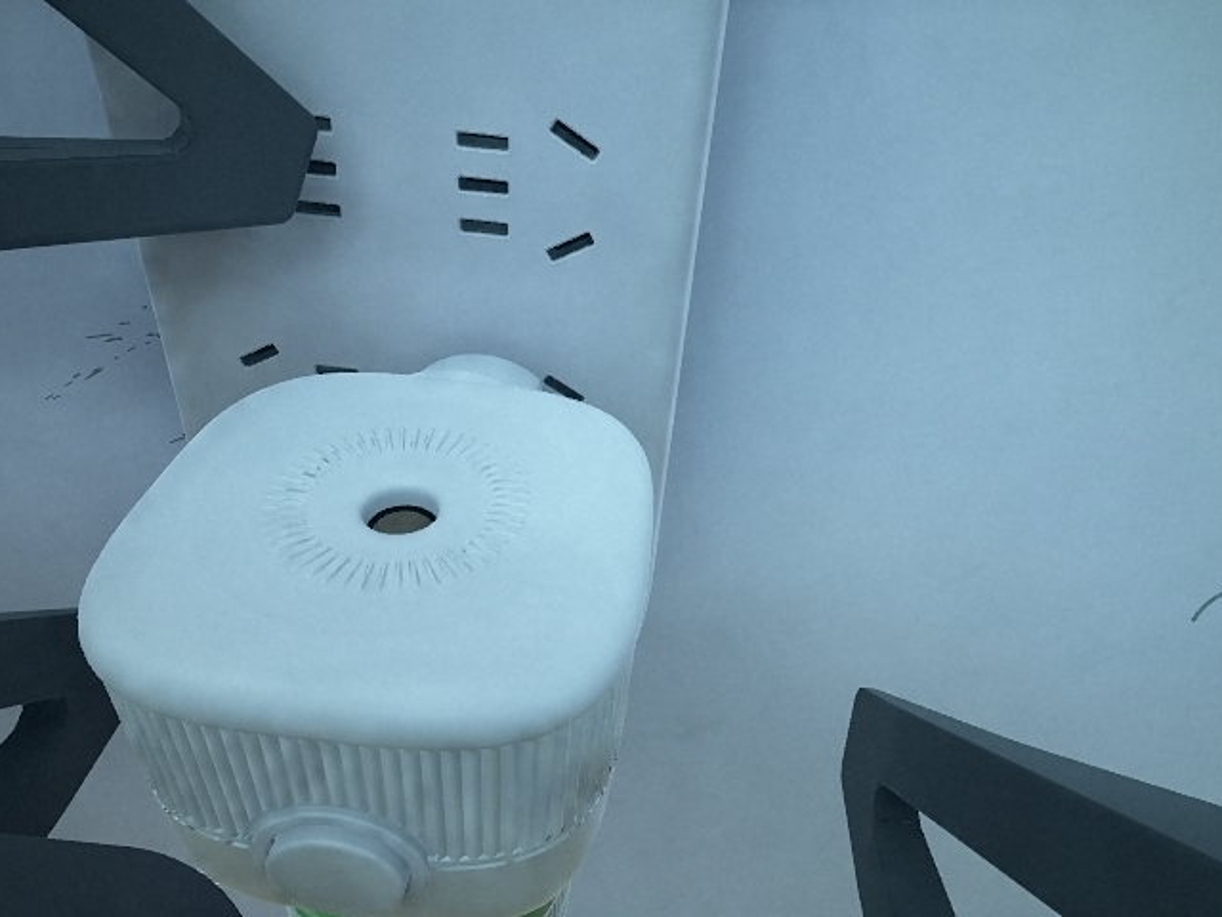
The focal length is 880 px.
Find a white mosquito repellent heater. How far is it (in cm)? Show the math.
Location: (291, 631)
Edge pixels: (78, 635), (637, 635)
Size in pixels = 637 - 78 = 559 px
Physical size ≈ 5.3 cm
Distance from the camera = focal length × physical size / size in pixels = 880 × 5.3 / 559 = 8.3 cm
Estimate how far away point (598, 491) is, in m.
0.105
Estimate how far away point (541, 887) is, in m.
0.103
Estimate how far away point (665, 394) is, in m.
0.148
